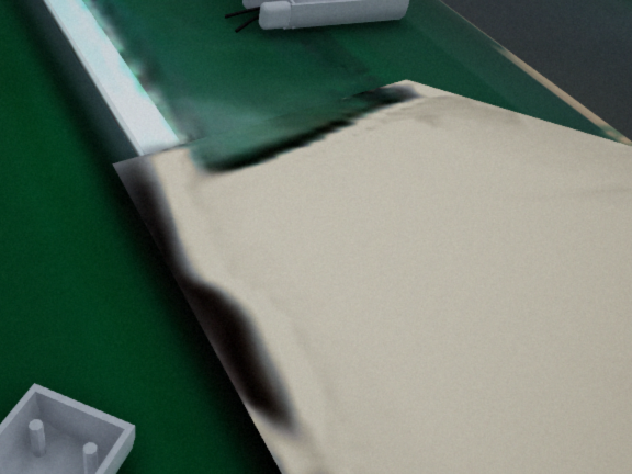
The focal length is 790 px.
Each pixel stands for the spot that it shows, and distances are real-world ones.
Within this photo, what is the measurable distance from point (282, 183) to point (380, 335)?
0.110 metres

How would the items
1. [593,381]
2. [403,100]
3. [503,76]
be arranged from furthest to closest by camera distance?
[503,76] > [403,100] > [593,381]

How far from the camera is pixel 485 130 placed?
1.592ft

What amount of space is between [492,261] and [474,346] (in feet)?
0.197

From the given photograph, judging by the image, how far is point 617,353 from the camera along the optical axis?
35.5 cm

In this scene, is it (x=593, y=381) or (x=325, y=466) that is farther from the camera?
(x=593, y=381)

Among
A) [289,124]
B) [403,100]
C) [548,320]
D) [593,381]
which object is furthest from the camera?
[403,100]

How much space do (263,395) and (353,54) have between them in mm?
303

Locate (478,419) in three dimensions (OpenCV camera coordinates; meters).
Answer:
(0.064, 0.072, 0.315)

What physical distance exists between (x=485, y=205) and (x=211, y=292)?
0.163 m

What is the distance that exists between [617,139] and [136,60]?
306 millimetres

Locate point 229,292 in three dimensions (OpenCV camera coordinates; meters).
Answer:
(-0.038, 0.024, 0.348)

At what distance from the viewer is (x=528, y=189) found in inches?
17.45

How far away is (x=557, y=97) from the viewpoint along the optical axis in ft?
1.762

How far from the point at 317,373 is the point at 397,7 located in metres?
0.343

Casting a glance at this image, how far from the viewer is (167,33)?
527mm

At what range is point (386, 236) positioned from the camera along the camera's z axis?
1.291 ft

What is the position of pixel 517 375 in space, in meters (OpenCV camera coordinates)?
(0.084, 0.058, 0.336)

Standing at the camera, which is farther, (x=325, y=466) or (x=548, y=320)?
(x=548, y=320)

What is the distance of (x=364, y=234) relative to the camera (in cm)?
39.2

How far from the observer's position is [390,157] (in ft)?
1.468

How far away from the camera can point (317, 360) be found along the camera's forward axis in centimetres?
32.6
